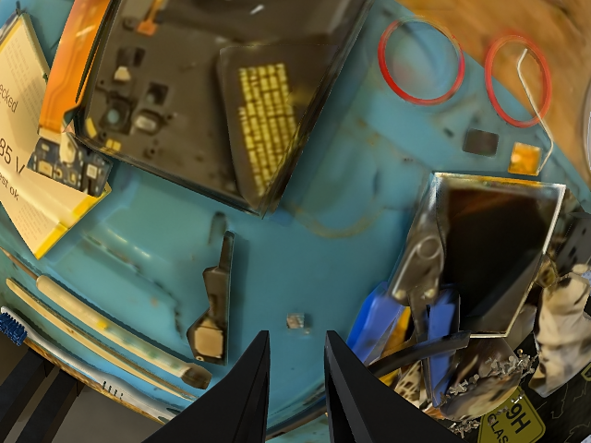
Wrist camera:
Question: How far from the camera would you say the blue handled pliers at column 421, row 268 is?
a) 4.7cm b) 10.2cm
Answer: b

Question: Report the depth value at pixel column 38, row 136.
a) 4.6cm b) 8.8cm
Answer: b

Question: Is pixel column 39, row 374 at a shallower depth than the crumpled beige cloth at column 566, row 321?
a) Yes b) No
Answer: b

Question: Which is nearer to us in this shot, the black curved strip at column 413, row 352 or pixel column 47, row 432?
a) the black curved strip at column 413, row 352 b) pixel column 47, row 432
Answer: a

